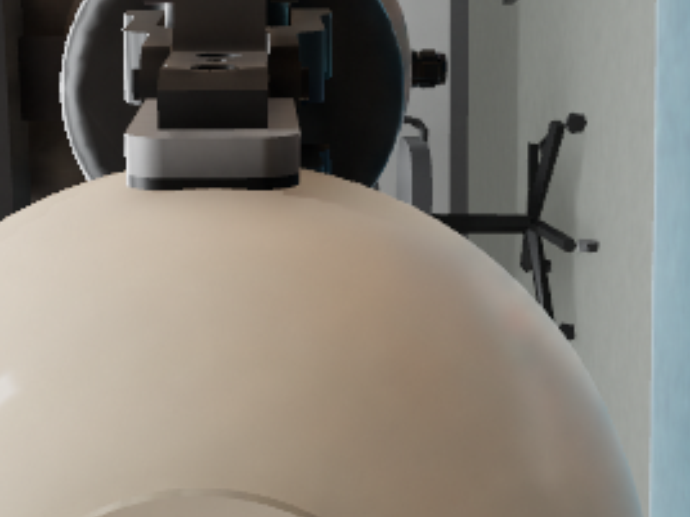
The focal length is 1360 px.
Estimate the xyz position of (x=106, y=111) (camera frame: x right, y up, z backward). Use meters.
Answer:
(-0.051, 0.032, -0.290)

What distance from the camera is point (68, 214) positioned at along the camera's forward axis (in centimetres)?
16.6

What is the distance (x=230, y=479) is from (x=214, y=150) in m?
0.049

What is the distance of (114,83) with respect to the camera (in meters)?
0.289

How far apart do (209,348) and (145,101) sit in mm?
70

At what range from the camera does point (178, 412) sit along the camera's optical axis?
0.444 feet

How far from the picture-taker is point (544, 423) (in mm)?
152

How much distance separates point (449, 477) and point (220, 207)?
0.144 ft

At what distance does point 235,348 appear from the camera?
0.139 meters

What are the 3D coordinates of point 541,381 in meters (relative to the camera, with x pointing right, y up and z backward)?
(0.022, -0.014, -0.157)

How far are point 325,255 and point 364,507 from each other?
0.103ft

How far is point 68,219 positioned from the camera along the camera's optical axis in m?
0.164

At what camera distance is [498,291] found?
170 millimetres

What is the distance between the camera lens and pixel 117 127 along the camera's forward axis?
11.46 inches

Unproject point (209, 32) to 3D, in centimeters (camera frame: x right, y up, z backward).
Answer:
(-2.0, 3.4, -20.3)

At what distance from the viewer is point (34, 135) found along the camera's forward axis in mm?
340
